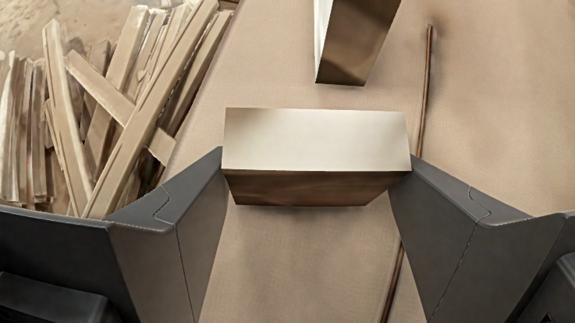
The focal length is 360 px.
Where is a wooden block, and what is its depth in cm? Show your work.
Location: (318, 143)
Edges: (222, 156), (410, 160)
Apparent size = sqrt((410 - 222)**2 + (160 - 156)**2) = 188 px
Actual size ~ 5.2 cm
Depth = focal length * actual size / apparent size = 360 * 5.2 / 188 = 10.0 cm
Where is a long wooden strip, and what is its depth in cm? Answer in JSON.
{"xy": [132, 33], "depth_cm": 112.7}
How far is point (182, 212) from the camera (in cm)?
7.0
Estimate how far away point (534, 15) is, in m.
0.183
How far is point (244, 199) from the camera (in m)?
0.128
